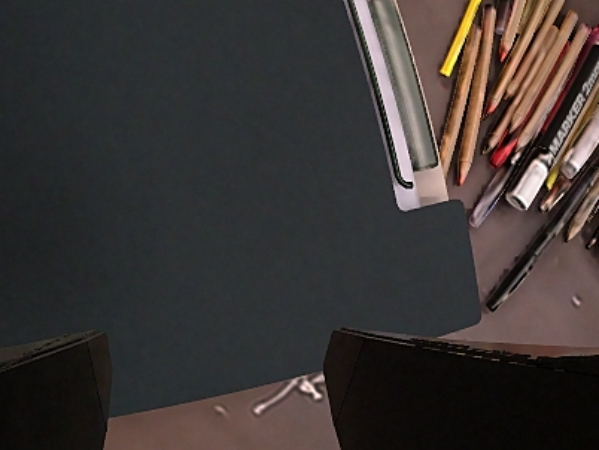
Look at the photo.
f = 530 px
The distance from the camera to the long yellow pencil near (456,48) is 318 mm.
The dark grey clipboard near (152,57) and the point at (371,401) differ in depth, and the closer of them is the point at (371,401).
Between the dark grey clipboard near (152,57) and the long yellow pencil near (456,48), the distance is 199 mm.
In camera coordinates, the point at (23,239) has a depth of 203 mm.
In the real scene, the point at (388,426) and the point at (437,291) are separated by 173 mm, point to point.
The estimated depth of the point at (437,291) from the camera is 238 mm.
The depth of the point at (182,231) is 216 mm.
The vector from the point at (182,231) to the point at (23,239) has a length of 69 mm.
